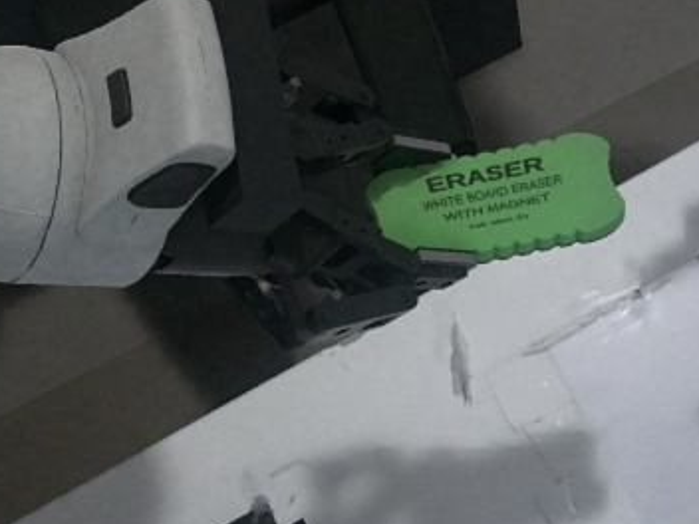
Operator: For this image, determine the depth of pixel <239, 175>. Roughly is fine.
Robot: 41 cm from the camera.
Operator: What's the depth of pixel <654, 380> in this frame? Roughly is fine.
Robot: The camera is 82 cm from pixel <654, 380>.
Operator: Please report the distance between the lens and pixel <203, 183>. Roughly is fine.
Robot: 42 cm or so.
Operator: depth of the green eraser seen at <533, 181>
Roughly is fine.
Robot: Its depth is about 58 cm.
Operator: camera to pixel <632, 411> distance pls
Roughly is fine.
Robot: About 82 cm.
Operator: Judging from the image, how far is the green eraser seen at <533, 181> from pixel <203, 183>? Roughly is fine.
Robot: They're about 21 cm apart.
Operator: If I drew a straight line from pixel <487, 58> to pixel <660, 217>, how long would it be? Roughly is fine.
Robot: About 90 cm.
Operator: Pixel <487, 58> is how far from the camera? Roughly is fine.
Robot: 172 cm.
